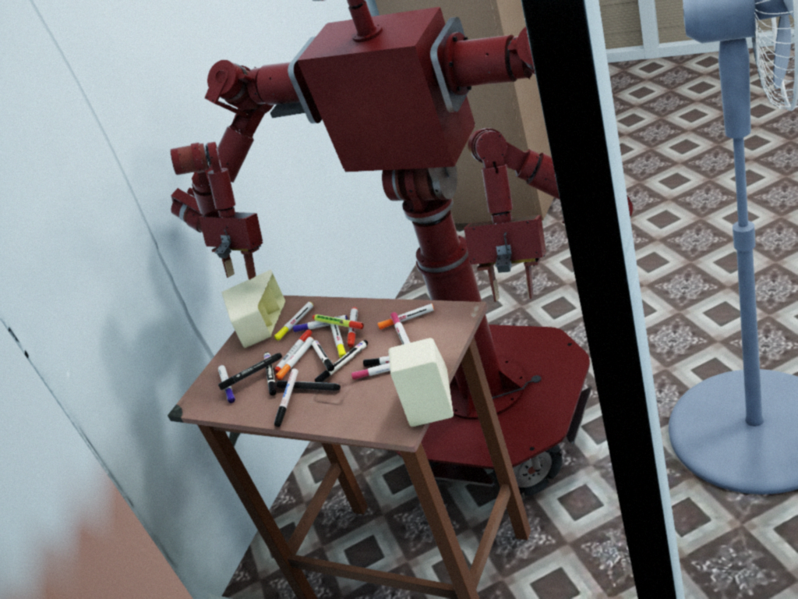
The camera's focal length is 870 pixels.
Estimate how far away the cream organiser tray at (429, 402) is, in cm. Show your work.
Actual span: about 16.2 cm
Opposite edges: (411, 342), (431, 422)
Span in the image = sqrt((431 - 411)^2 + (422 - 342)^2) = 82 px
Depth = focal length * actual span / span in the image = 870 * 16.2 / 82 = 171.9 cm
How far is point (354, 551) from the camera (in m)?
2.448
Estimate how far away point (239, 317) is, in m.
1.976
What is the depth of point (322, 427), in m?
1.728
